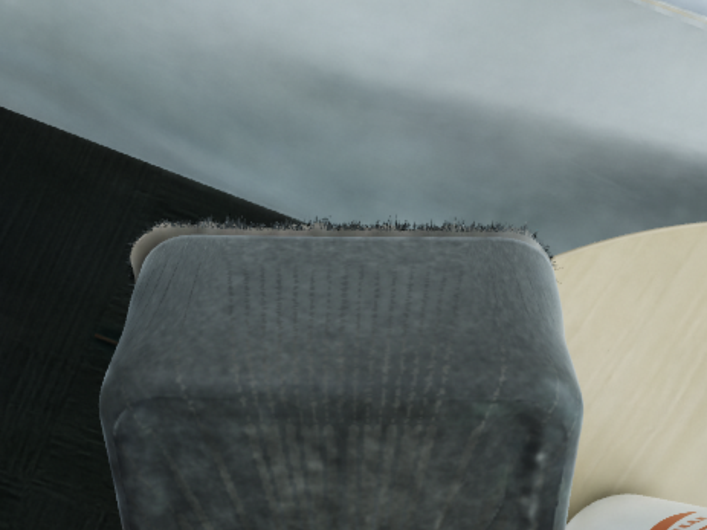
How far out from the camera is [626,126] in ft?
1.785

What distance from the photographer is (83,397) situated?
109.9 centimetres

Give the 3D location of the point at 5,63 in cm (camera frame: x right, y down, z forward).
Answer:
(-37.6, -21.8, 93.7)

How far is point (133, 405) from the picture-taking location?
83 millimetres

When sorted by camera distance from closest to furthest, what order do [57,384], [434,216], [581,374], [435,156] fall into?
1. [581,374]
2. [435,156]
3. [434,216]
4. [57,384]

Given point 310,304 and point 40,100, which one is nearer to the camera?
point 310,304

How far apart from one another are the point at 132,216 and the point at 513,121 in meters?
0.682

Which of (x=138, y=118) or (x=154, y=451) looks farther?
(x=138, y=118)

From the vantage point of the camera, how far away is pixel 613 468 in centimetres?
47.1

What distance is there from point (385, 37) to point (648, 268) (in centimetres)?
21.5

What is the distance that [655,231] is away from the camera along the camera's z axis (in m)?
0.498

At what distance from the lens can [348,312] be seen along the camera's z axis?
0.089 metres

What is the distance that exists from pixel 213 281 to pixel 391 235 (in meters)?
0.023

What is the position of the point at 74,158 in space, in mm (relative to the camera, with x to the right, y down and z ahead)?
(-372, -142, 1155)

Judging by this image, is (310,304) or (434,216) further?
(434,216)

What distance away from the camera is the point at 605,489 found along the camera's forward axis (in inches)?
18.43

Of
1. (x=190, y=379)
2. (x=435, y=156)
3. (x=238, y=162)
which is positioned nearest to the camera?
(x=190, y=379)

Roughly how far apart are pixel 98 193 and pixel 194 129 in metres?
0.296

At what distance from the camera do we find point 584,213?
2.381 ft

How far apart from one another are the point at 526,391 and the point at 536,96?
0.493 meters

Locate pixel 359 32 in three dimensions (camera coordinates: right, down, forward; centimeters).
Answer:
(0.4, -14.9, 55.3)

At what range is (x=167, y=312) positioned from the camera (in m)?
0.089

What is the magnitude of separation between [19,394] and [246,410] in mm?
1100
